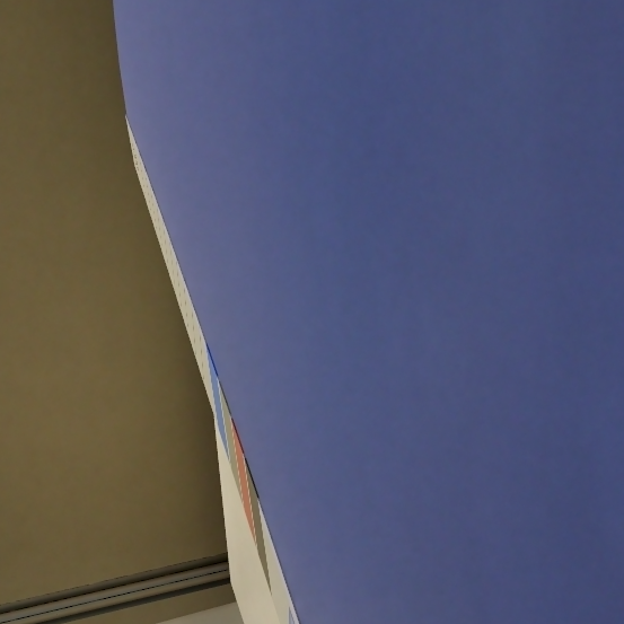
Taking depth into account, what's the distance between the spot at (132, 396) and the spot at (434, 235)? Just about 21.0 inches.
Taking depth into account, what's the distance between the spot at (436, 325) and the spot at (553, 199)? Just about 1.2 inches.
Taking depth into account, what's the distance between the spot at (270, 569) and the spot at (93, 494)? Just about 17.4 inches.
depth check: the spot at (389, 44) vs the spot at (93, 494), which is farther That's the spot at (93, 494).
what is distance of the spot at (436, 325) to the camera Close to 4.9 inches.
